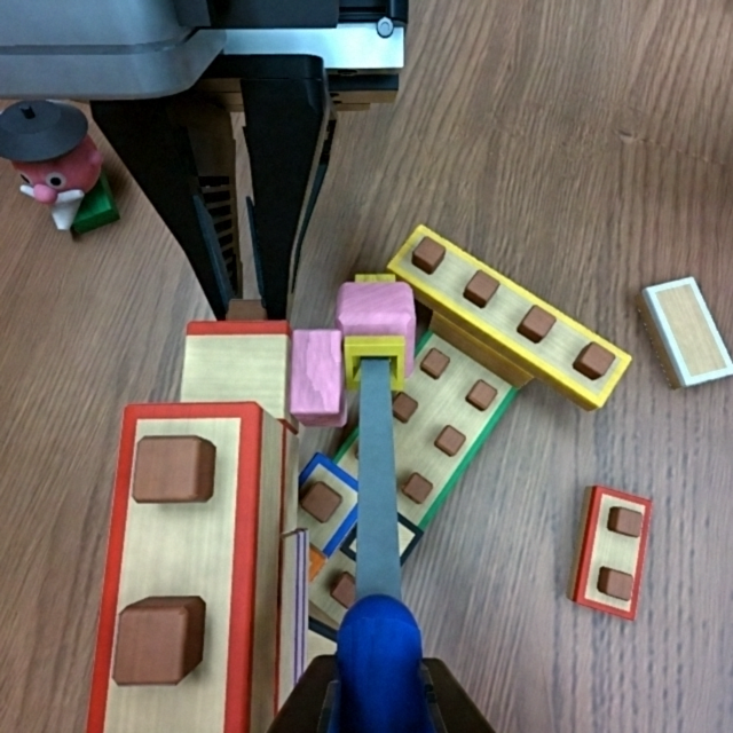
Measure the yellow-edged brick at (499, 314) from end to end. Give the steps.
Physical span ≈ 12.7 cm
Edges: (398, 250), (613, 387)
Span in pixels = √((613 - 398)² + (387 - 250)²) = 255 px
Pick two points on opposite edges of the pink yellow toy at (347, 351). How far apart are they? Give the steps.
Physical span ≈ 4.0 cm
Edges: (290, 351), (413, 351)
Span in pixels = 413 - 290 = 123 px
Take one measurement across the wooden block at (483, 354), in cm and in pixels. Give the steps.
Physical span ≈ 6.3 cm
Edges: (431, 320), (526, 383)
Span in pixels = √((526 - 431)² + (383 - 320)²) = 114 px
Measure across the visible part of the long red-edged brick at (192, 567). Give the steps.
Physical span ≈ 4.0 cm
Edges: (105, 564), (278, 570)
Span in pixels = √((278 - 105)² + (570 - 564)²) = 173 px
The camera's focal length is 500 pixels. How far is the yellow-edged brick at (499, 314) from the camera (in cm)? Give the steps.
Distance = focal length · physical span / span in pixels = 500 · 12.7 / 255 = 24.9 cm
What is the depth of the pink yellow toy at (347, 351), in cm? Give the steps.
Distance = focal length · physical span / span in pixels = 500 · 4.0 / 123 = 16.3 cm
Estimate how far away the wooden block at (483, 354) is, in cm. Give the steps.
Distance = focal length · physical span / span in pixels = 500 · 6.3 / 114 = 27.6 cm
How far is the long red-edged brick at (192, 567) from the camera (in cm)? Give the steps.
Distance = focal length · physical span / span in pixels = 500 · 4.0 / 173 = 11.6 cm
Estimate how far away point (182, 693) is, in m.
0.099
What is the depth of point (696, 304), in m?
0.304
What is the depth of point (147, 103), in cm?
12.3
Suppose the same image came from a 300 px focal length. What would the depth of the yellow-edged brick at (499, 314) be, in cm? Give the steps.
Distance = focal length · physical span / span in pixels = 300 · 12.7 / 255 = 14.9 cm
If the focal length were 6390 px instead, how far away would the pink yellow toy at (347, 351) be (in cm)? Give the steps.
Distance = focal length · physical span / span in pixels = 6390 · 4.0 / 123 = 207.8 cm
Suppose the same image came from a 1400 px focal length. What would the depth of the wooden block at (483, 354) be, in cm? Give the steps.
Distance = focal length · physical span / span in pixels = 1400 · 6.3 / 114 = 77.4 cm
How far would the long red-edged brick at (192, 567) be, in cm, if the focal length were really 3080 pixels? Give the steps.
Distance = focal length · physical span / span in pixels = 3080 · 4.0 / 173 = 71.2 cm
